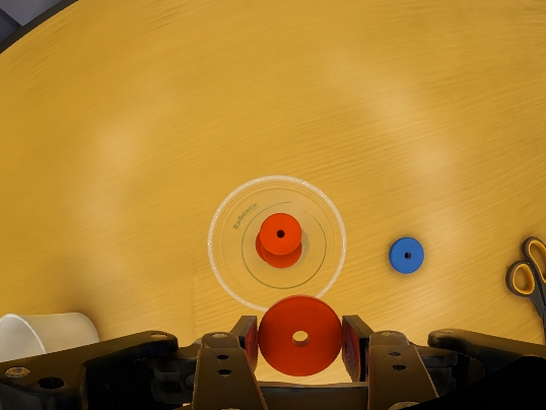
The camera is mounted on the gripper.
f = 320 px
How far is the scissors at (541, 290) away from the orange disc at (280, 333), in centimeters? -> 36.3 cm.
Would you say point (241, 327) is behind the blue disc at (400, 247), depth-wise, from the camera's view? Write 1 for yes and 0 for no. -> 0
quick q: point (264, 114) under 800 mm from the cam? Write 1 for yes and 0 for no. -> 1
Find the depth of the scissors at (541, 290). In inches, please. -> 11.1 in.
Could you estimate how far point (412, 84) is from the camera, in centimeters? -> 33.3 cm.
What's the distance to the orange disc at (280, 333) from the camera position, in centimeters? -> 13.0 cm.
